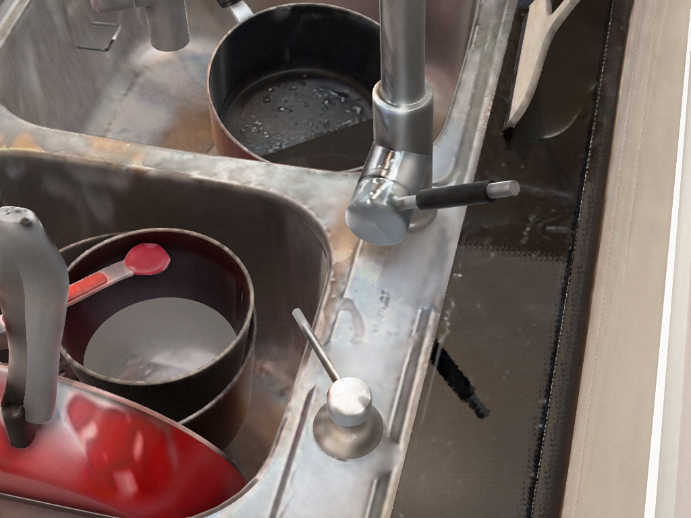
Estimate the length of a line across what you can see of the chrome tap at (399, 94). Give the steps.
Real size ≈ 4.0 cm
Edges: (372, 91), (433, 99)
Apparent size = √((433 - 372)² + (99 - 91)²) = 62 px
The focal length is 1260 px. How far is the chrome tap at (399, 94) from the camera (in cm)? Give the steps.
Depth = focal length × real size / apparent size = 1260 × 4.0 / 62 = 81.3 cm
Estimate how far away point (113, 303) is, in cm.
94.8
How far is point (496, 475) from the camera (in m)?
0.73
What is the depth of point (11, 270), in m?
0.59
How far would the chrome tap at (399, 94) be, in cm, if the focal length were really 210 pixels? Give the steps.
Depth = focal length × real size / apparent size = 210 × 4.0 / 62 = 13.5 cm
